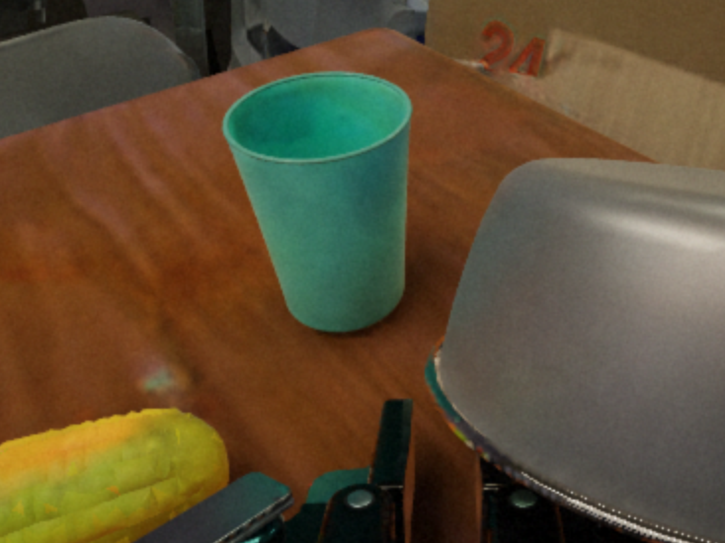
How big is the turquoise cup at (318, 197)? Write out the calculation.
True span ≈ 7.7 cm
Endpoints: (318, 73), (318, 329)
Span in pixels = 329 - 73 = 256 px
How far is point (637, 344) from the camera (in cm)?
10.3
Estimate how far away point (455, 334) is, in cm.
13.8
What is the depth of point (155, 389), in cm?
19.2
